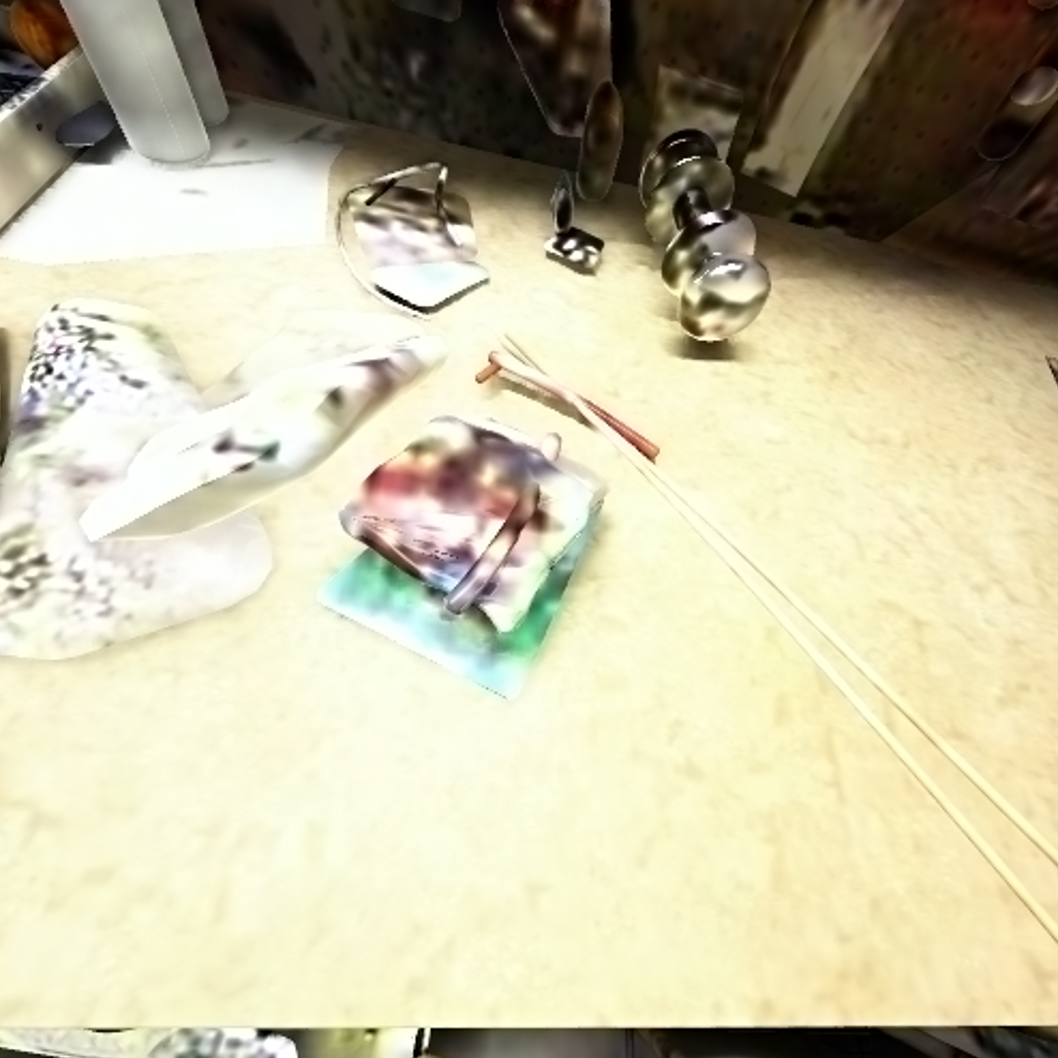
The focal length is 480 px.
(1) Determine the length of the shiny metal knob.
Solution: 14.9 centimetres
(2) Judging from the image, how far is the plastic bag at pixel (335,390) from the clear plastic packaging at pixel (382,208)?
Solution: 24.5 centimetres
(3) Tell me how far into the scene the plastic bag at pixel (335,390) sits, measured from the camera.
Solution: 20.0 centimetres
